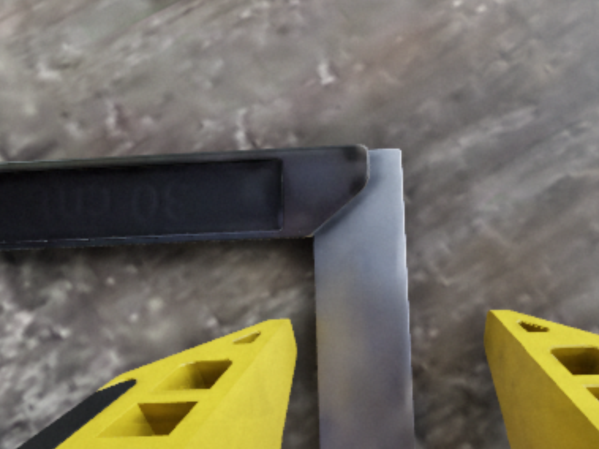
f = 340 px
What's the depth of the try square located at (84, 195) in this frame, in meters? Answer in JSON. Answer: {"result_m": 0.114}
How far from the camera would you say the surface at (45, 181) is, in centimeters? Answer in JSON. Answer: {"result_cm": 11.8}
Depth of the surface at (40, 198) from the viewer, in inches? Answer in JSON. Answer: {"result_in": 4.6}
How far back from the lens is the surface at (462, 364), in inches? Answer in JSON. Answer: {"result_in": 3.5}
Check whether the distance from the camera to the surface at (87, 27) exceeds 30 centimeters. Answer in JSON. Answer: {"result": false}
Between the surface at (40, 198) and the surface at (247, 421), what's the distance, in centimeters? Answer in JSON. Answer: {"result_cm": 9.0}
